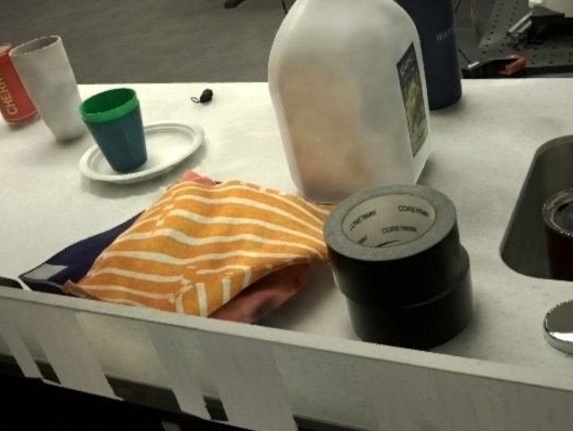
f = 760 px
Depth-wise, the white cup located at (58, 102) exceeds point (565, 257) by 0.392 m.
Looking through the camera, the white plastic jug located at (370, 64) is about 0.749 m away.
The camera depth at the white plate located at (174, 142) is 1.098 m.
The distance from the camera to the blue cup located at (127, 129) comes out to 1.012 m.
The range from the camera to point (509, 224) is 0.768 m.
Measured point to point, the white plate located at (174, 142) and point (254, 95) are 0.159 m apart.
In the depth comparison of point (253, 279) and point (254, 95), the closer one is point (253, 279).
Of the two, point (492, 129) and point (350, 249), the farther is point (492, 129).
